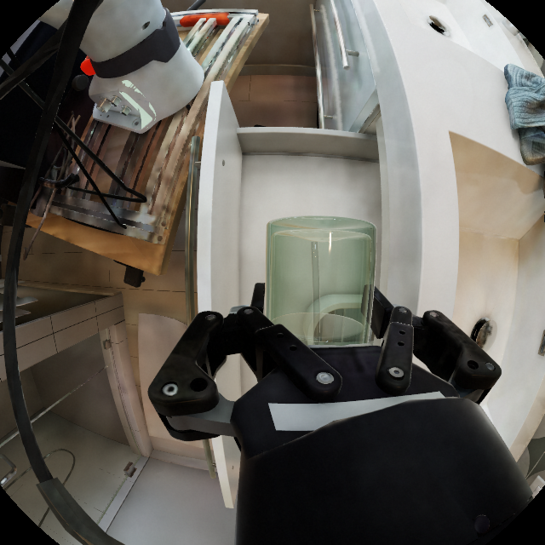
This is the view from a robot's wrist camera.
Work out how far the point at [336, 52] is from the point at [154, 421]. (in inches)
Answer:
74.2 inches
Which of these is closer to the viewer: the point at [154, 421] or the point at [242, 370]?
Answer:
the point at [242, 370]
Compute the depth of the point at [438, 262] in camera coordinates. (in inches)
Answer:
7.4 inches
